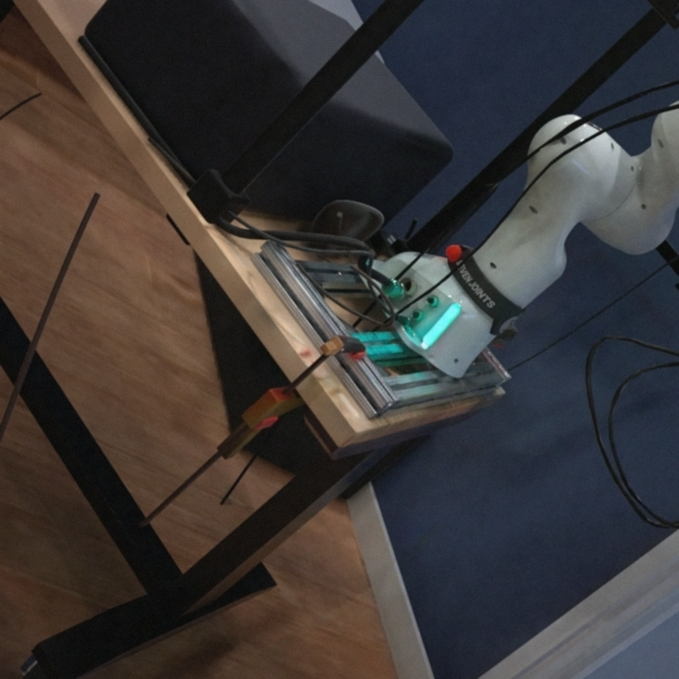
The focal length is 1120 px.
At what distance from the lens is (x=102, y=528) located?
6.846 feet

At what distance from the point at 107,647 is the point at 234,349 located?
1.239m

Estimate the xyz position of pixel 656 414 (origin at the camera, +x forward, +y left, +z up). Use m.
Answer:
(2.313, -0.655, -0.154)

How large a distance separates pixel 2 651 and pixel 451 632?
1068 millimetres

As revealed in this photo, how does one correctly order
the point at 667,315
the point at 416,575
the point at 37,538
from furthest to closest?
the point at 416,575 → the point at 667,315 → the point at 37,538

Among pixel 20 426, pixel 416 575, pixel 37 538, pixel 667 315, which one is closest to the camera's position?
pixel 37 538

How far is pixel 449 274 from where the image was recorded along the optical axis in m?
1.531

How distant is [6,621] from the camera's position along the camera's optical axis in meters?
1.761

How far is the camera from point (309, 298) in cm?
145.8

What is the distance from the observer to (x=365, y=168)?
1.708 meters

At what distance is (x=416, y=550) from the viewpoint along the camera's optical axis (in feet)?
8.641

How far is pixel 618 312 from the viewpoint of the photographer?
251.0 centimetres

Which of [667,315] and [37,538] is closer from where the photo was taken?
[37,538]

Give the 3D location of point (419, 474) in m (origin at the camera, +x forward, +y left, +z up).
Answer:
(2.741, -0.196, -0.331)

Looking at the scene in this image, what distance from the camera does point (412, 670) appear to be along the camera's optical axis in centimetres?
246.0

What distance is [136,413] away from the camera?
8.001 feet

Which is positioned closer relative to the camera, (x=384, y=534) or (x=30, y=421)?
(x=30, y=421)

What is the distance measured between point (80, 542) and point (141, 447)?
37.5cm

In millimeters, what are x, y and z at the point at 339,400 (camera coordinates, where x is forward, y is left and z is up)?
(1401, 0, -77)

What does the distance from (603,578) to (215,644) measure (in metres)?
0.777

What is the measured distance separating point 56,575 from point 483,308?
889mm

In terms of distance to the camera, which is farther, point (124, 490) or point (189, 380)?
point (189, 380)

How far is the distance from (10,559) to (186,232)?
2.376ft
